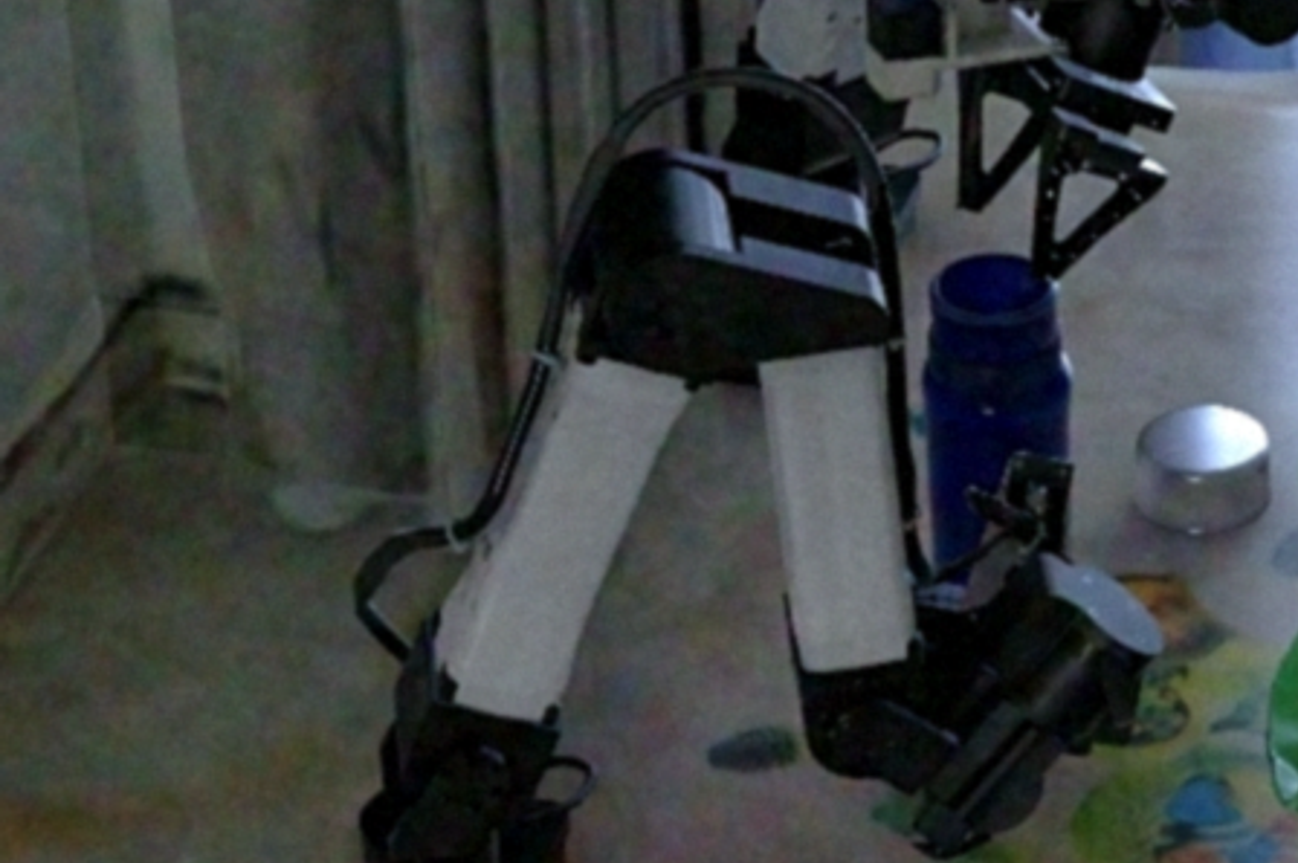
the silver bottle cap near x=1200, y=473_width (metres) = 0.07
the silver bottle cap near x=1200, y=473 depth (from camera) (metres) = 3.65
